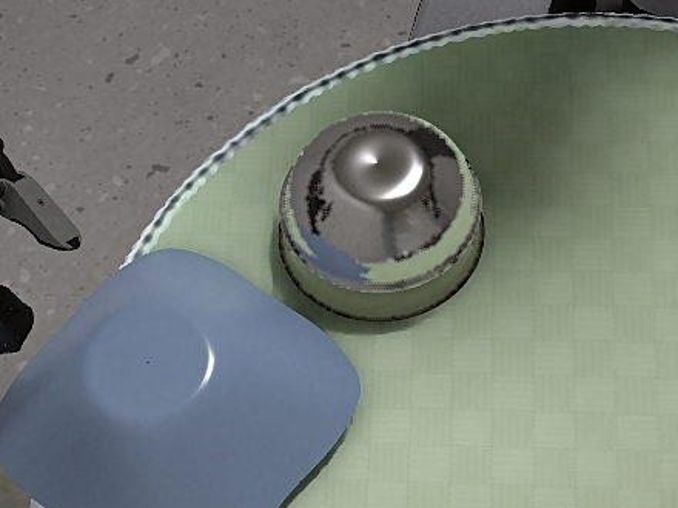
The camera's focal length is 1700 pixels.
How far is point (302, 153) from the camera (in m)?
1.020
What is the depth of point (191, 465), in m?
0.948
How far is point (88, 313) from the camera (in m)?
1.028
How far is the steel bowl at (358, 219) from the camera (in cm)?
100.6
